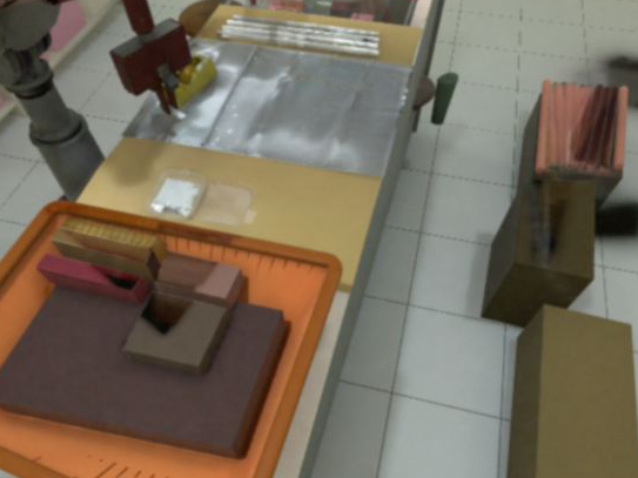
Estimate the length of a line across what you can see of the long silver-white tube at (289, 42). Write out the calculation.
Actual size ~ 47.0 cm
Endpoints: (217, 33), (379, 53)
Size in the image = sqrt((379 - 217)**2 + (53 - 33)**2) = 163 px
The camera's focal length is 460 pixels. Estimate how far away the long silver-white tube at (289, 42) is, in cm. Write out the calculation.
Distance = focal length * actual size / size in the image = 460 * 47.0 / 163 = 132.6 cm
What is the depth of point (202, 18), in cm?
183.6
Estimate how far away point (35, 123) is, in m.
1.245
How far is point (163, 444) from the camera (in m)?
0.722
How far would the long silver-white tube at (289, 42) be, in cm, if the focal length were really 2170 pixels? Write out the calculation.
Distance = focal length * actual size / size in the image = 2170 * 47.0 / 163 = 625.7 cm
